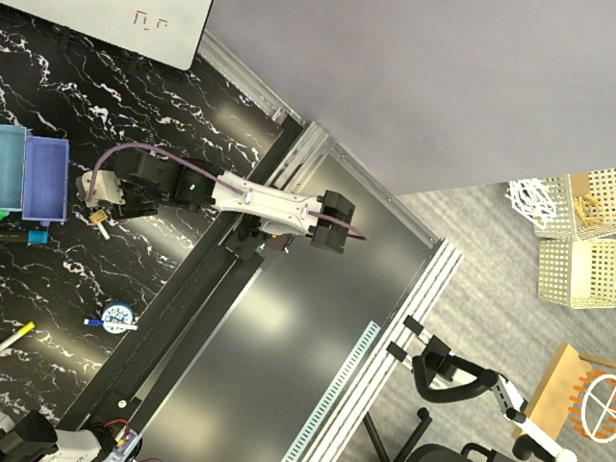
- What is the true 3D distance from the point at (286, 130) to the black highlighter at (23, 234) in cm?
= 65.5
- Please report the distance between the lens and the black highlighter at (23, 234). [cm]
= 99.0
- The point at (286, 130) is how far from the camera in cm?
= 123.5
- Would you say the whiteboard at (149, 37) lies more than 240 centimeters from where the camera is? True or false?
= false
